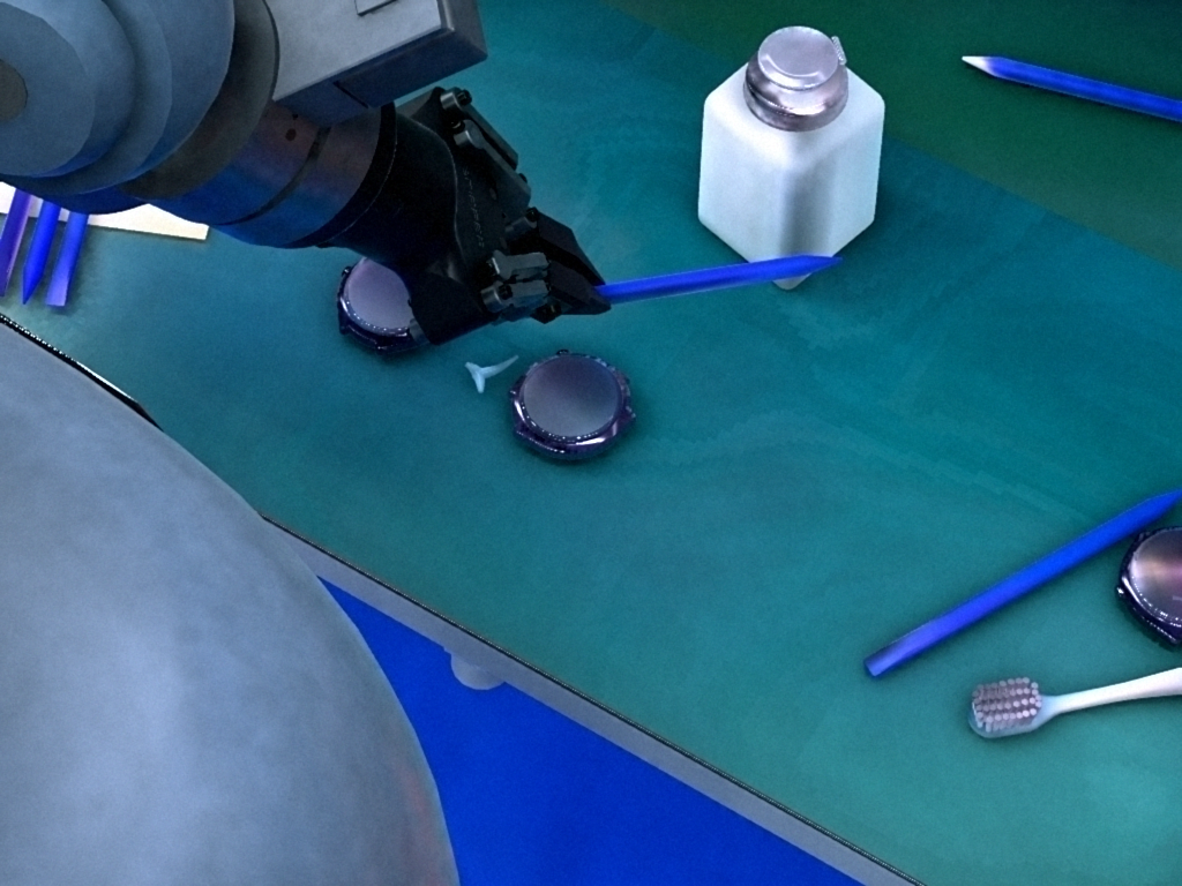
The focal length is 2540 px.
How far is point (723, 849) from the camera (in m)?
1.731
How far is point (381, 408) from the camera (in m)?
1.026
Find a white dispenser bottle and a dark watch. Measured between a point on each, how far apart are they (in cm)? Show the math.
White dispenser bottle: pixel (765, 204), depth ~ 101.4 cm
Dark watch: pixel (571, 402), depth ~ 100.9 cm
Gap in the image plane ~ 11.1 cm
Depth gap = 101.4 - 100.9 = 0.5 cm
Straight-line distance = sqrt(gap in the image plane**2 + depth gap**2) = sqrt(11.1**2 + 0.5**2) = 11.1 cm
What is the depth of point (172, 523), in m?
0.381
